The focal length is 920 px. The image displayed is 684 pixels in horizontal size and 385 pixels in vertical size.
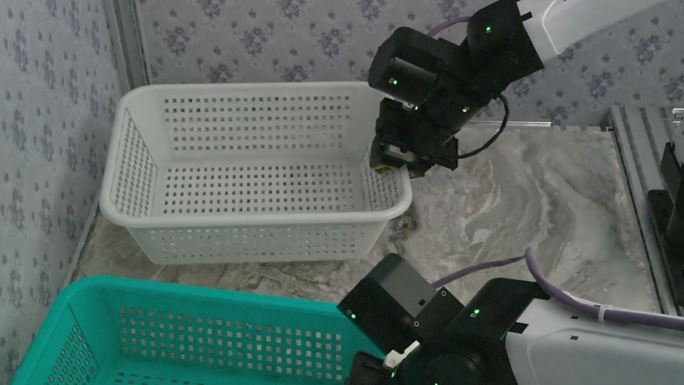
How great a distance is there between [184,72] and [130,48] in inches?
4.27

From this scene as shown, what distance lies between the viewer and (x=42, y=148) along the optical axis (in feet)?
3.521

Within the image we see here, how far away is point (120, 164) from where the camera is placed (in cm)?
109.6

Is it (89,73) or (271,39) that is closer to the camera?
(89,73)

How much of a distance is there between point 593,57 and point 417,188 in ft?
1.131

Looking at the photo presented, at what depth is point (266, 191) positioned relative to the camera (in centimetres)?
120.2

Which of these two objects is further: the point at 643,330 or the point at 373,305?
the point at 373,305

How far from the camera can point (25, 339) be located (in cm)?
103.4

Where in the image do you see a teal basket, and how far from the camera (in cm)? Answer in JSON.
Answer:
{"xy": [102, 314], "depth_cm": 98.4}

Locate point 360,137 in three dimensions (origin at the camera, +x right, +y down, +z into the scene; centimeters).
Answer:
(2.4, -7.4, 123.8)

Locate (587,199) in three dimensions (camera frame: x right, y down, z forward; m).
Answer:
(0.333, 0.010, 1.251)

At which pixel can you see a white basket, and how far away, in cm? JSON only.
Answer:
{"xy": [143, 228], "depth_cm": 102.5}

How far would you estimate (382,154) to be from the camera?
1054mm

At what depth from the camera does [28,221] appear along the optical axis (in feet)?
3.396

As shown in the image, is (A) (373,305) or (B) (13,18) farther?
(B) (13,18)

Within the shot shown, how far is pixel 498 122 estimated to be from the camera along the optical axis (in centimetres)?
139.8

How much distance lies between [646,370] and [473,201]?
0.688 m

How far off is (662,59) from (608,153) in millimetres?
170

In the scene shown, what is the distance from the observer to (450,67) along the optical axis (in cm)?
95.1
